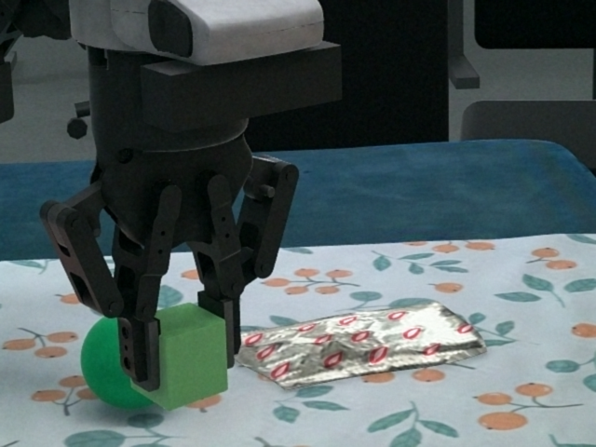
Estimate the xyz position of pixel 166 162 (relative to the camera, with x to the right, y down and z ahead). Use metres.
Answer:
(-0.062, -0.029, 0.820)

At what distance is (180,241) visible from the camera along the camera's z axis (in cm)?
83.6

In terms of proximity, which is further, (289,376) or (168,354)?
(289,376)

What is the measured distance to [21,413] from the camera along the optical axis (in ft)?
3.53

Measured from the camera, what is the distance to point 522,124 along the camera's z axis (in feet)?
8.96

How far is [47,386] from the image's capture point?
1115 mm

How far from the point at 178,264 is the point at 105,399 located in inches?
11.40

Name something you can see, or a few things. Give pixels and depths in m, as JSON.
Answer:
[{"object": "small light green cube", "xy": [183, 373], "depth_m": 0.848}, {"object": "silver foil packet", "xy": [359, 338], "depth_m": 1.156}]

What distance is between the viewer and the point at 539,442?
3.323 ft

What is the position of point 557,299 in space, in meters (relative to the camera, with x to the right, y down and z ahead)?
(0.185, 0.054, 1.239)

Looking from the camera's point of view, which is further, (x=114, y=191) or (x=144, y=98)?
(x=114, y=191)

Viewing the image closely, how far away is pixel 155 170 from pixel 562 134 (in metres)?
1.91

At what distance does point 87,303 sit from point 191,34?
160mm

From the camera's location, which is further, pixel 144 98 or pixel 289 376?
pixel 289 376

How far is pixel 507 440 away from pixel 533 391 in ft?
0.24

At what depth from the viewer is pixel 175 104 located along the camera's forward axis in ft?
2.41

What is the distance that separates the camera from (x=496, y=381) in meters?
1.10

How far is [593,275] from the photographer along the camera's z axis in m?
1.29
